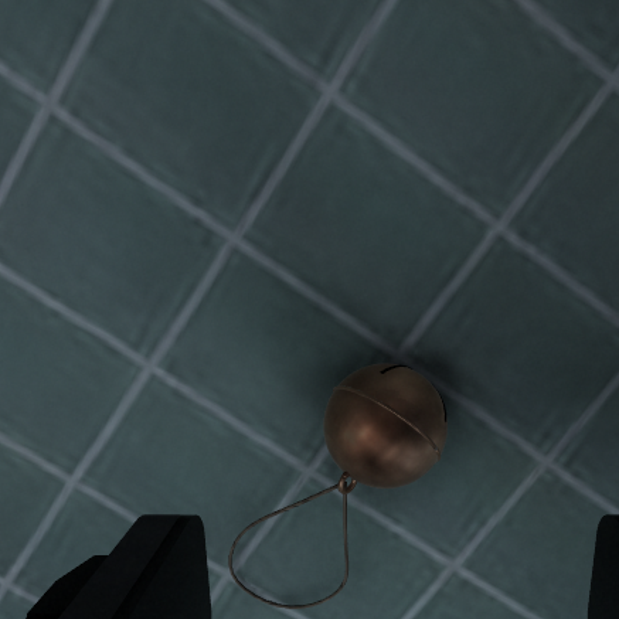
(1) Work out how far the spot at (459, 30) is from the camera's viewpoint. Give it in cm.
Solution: 11.7
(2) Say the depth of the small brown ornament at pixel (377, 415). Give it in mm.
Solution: 107
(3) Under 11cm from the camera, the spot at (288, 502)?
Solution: No
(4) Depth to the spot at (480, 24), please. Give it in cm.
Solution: 11.7
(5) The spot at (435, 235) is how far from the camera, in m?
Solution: 0.125
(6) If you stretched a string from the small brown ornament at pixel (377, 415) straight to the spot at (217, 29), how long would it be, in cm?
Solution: 8.6
